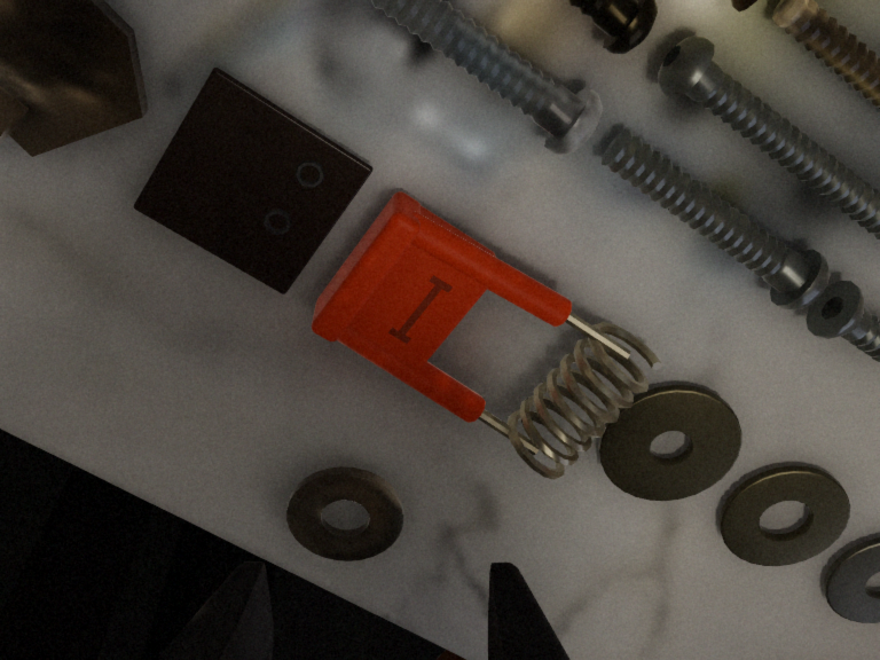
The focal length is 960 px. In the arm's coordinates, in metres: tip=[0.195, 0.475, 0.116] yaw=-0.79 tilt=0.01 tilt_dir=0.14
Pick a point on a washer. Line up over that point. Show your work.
Washer: at (337, 544)
Where the gripper would land: (386, 475)
Error right in the image ~ -0.009 m
Error up in the image ~ -0.012 m
Image right, in the arm's axes = (cos(yaw), sin(yaw)) = (cos(-0.79), sin(-0.79)) = (0.704, -0.710)
Image up, in the arm's axes = (-sin(yaw), cos(yaw)) = (0.710, 0.704)
Move = error right * image right + error up * image up = -0.009 * (0.704, -0.710) + (-0.012) * (0.710, 0.704) = (-0.015, -0.002) m
Target = tip + move = (0.195, 0.475) + (-0.015, -0.002) = (0.180, 0.473) m
Length of the move = sqrt((-0.015)**2 + (-0.002)**2) = 0.015 m
Lined up before the move (within 0.02 m)? 0.015 < 0.02, so yes
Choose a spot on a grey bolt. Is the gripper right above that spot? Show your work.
Grey bolt: at (681, 197)
Where the gripper would land: (386, 475)
Error right in the image ~ 0.037 m
Error up in the image ~ 0.049 m
Image right, in the arm's axes = (cos(yaw), sin(yaw)) = (cos(-0.79), sin(-0.79)) = (0.704, -0.710)
Image up, in the arm's axes = (-sin(yaw), cos(yaw)) = (0.710, 0.704)
Move = error right * image right + error up * image up = 0.037 * (0.704, -0.710) + 0.049 * (0.710, 0.704) = (0.061, 0.008) m
Target = tip + move = (0.195, 0.475) + (0.061, 0.008) = (0.256, 0.483) m
Length of the move = sqrt(0.061**2 + 0.008**2) = 0.062 m
Lined up (within 0.02 m)? 0.062 >= 0.02, so no
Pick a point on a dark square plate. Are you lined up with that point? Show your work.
Dark square plate: at (260, 209)
Where the gripper would land: (386, 475)
Error right in the image ~ -0.015 m
Error up in the image ~ 0.046 m
Image right, in the arm's axes = (cos(yaw), sin(yaw)) = (cos(-0.79), sin(-0.79)) = (0.704, -0.710)
Image up, in the arm's axes = (-sin(yaw), cos(yaw)) = (0.710, 0.704)
Move = error right * image right + error up * image up = -0.015 * (0.704, -0.710) + 0.046 * (0.710, 0.704) = (0.022, 0.043) m
Target = tip + move = (0.195, 0.475) + (0.022, 0.043) = (0.217, 0.518) m
Length of the move = sqrt(0.022**2 + 0.043**2) = 0.048 m
Lined up (within 0.02 m)? 0.048 >= 0.02, so no
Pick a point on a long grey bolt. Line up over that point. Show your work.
Long grey bolt: at (777, 135)
Where the gripper would land: (386, 475)
Error right in the image ~ 0.048 m
Error up in the image ~ 0.057 m
Image right, in the arm's axes = (cos(yaw), sin(yaw)) = (cos(-0.79), sin(-0.79)) = (0.704, -0.710)
Image up, in the arm's axes = (-sin(yaw), cos(yaw)) = (0.710, 0.704)
Move = error right * image right + error up * image up = 0.048 * (0.704, -0.710) + 0.057 * (0.710, 0.704) = (0.074, 0.006) m
Target = tip + move = (0.195, 0.475) + (0.074, 0.006) = (0.269, 0.481) m
Length of the move = sqrt(0.074**2 + 0.006**2) = 0.074 m
Lined up before the move (within 0.02 m)? 0.074 >= 0.02, so no
